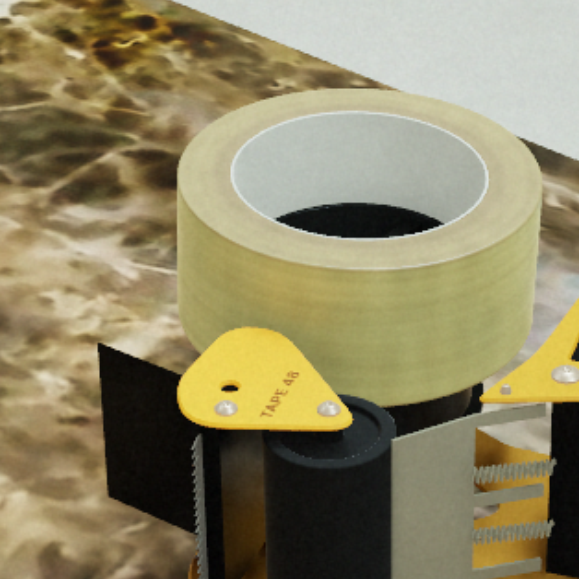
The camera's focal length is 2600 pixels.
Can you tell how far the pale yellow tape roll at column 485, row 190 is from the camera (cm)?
Measured from the camera, the pale yellow tape roll at column 485, row 190 is 77.7 cm away.

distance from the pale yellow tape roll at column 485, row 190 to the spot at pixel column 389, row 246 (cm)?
Measured point to point, the pale yellow tape roll at column 485, row 190 and the spot at pixel column 389, row 246 are 4.4 cm apart.

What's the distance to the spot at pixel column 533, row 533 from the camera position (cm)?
The spot at pixel column 533, row 533 is at a depth of 74.0 cm.

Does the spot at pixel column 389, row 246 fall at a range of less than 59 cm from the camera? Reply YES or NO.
NO

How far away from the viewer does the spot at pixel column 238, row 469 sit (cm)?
The z-distance from the camera to the spot at pixel column 238, row 469 is 73.2 cm.

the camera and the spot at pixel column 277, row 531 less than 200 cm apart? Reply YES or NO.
YES

